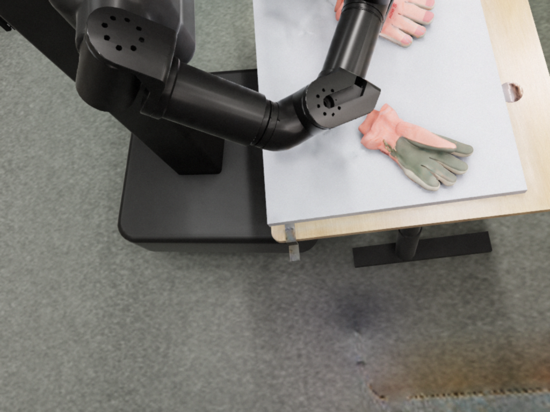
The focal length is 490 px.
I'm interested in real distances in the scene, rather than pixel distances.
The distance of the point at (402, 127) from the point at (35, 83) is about 172 cm.
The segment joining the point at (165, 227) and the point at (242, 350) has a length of 47 cm.
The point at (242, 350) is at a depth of 155 cm.
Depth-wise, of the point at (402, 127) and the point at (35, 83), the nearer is the point at (402, 127).
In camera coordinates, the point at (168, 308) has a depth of 164 cm.
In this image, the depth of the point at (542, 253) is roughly 146 cm.
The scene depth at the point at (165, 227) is 146 cm.
